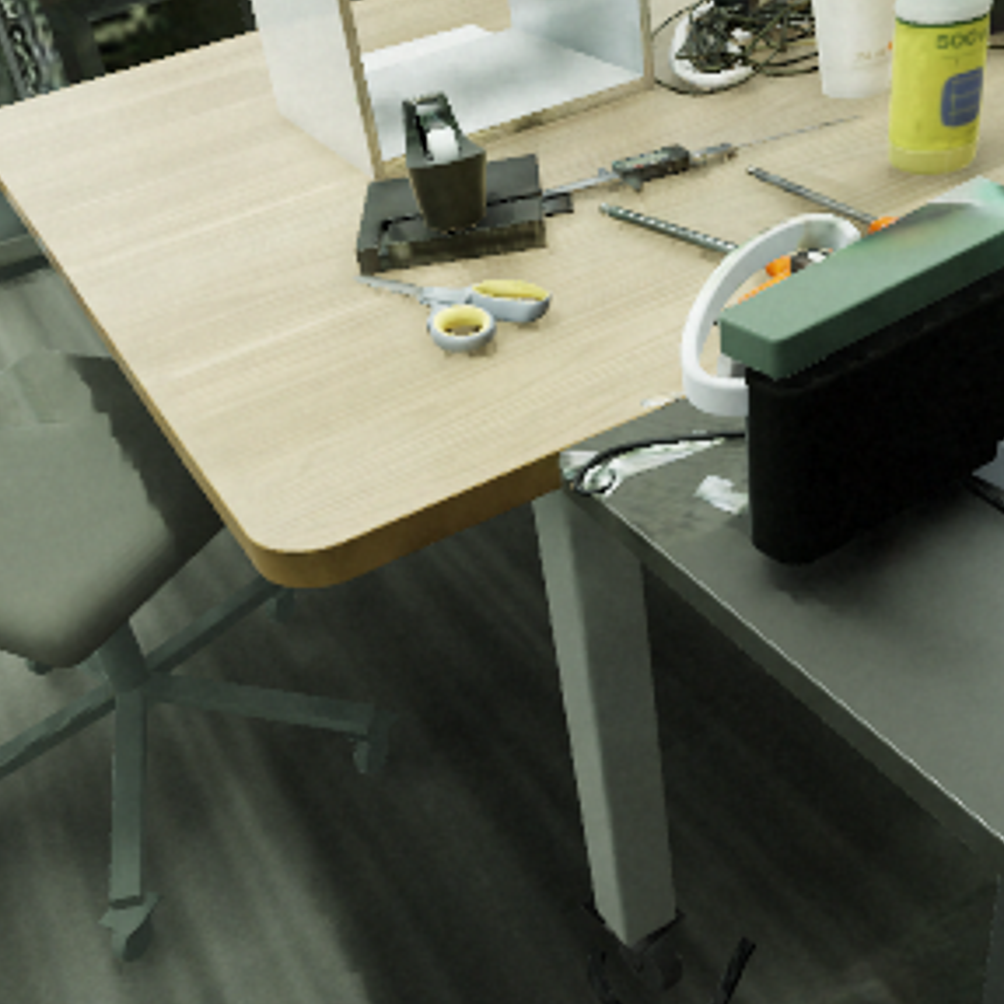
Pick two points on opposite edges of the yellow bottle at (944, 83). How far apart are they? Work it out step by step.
True size ≈ 6.7 cm
Endpoints: (892, 78), (982, 87)
Size in the image = √((982 − 892)² + (87 − 78)²) = 90 px
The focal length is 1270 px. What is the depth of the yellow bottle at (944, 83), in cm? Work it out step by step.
Depth = focal length × true size / size in the image = 1270 × 6.7 / 90 = 94.5 cm
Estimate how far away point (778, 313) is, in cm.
53.6
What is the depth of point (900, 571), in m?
0.591
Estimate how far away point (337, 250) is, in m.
1.088
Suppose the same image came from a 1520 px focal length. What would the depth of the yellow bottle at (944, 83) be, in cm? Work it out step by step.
Depth = focal length × true size / size in the image = 1520 × 6.7 / 90 = 113.2 cm
